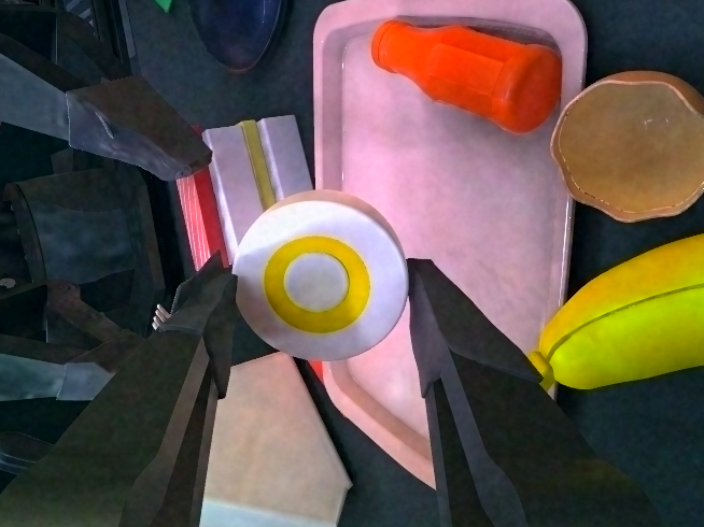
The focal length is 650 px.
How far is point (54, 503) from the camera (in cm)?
8.8
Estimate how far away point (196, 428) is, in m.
0.131
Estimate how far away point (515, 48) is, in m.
0.213
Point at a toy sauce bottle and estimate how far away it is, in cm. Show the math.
Location: (491, 81)
Opposite edges: (456, 106), (475, 31)
Size in the image = √((475 - 456)² + (106 - 31)²) = 77 px
Actual size ≈ 2.6 cm
Distance from the camera = focal length · actual size / size in the image = 650 · 2.6 / 77 = 21.9 cm
